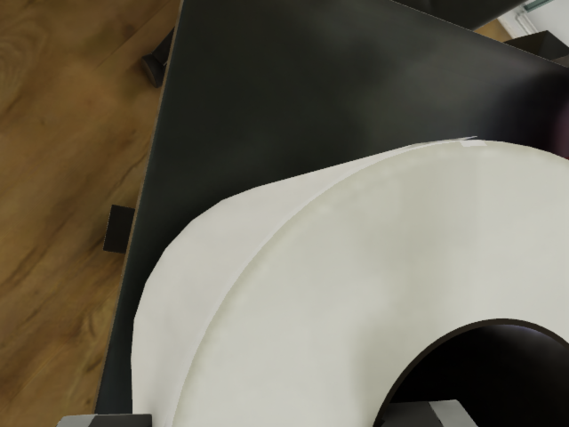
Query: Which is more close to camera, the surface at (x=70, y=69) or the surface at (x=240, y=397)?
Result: the surface at (x=240, y=397)
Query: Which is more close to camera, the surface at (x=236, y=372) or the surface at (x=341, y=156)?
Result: the surface at (x=236, y=372)
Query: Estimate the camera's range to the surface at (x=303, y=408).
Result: 0.08 metres
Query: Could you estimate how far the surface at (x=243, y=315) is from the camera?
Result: 0.08 metres
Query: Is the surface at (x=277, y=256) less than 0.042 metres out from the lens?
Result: no
